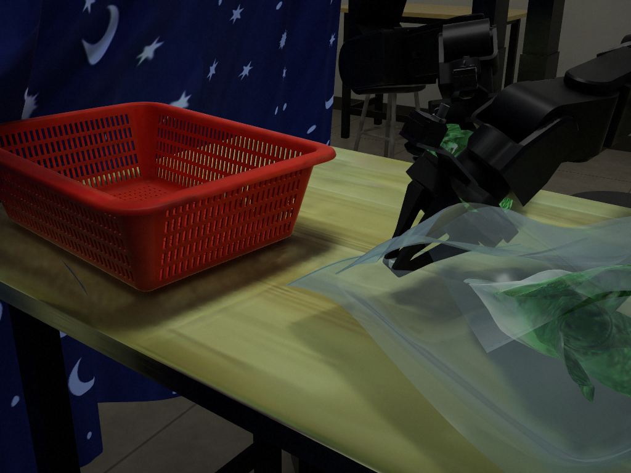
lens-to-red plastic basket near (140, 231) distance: 0.589 m
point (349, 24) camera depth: 1.180 m
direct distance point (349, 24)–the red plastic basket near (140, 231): 0.721 m
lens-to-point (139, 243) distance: 0.596 m
